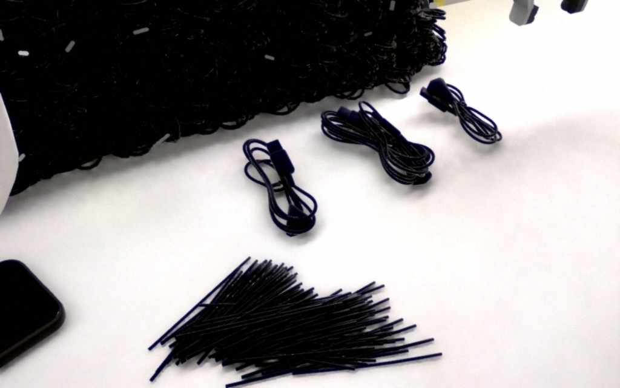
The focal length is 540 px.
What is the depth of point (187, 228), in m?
0.43
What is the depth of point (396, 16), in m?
0.57
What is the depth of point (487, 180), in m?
0.51
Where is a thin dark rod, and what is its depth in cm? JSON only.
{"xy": [390, 361], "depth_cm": 35.6}
